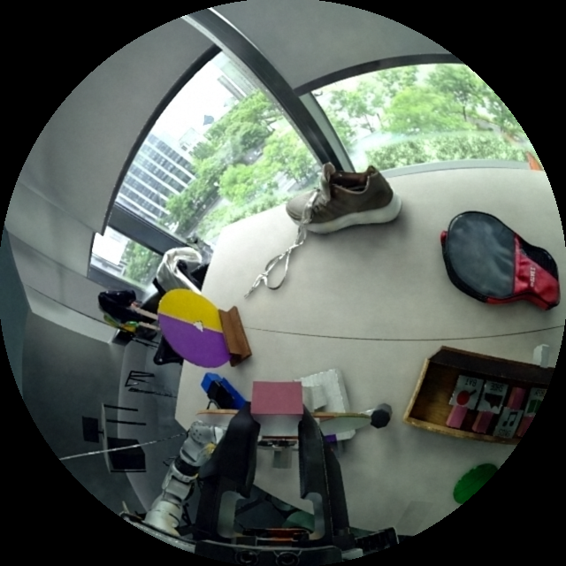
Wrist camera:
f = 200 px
Prompt: How far does the arm still need to advance before the fingertips are even with the brown holder at pixel (234, 329)?
Response: 34.9 cm

Prompt: What three-part shift, in the hand's frame, reaches the brown shoe at pixel (346, 209)?
Response: Right by 13.3 cm, up by 10.6 cm, forward by 33.9 cm

Prompt: Give the horizontal offset in the image from the fingertips to the brown holder at pixel (234, 329).
Response: Left by 12.2 cm

Prompt: Sideways and up-down adjustment to point the claw at the bat picture tile at pixel (461, 401)?
Response: Right by 25.9 cm, down by 12.3 cm

Prompt: Robot, how far forward along the gripper's pointing direction is the bat picture tile at pixel (461, 401) from your fingertips?
Response: 2.8 cm

